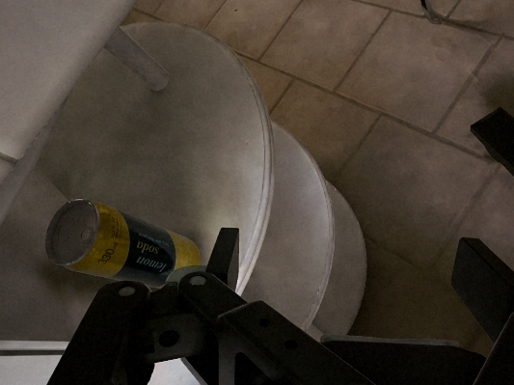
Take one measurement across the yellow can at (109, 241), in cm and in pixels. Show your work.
Actual span ~ 14.2 cm
Opposite edges: (48, 228), (199, 261)
Span in the image = sqrt((199 - 48)**2 + (261 - 228)**2) = 155 px
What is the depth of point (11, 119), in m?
0.161
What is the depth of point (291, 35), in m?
1.293
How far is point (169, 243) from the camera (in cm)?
37.5
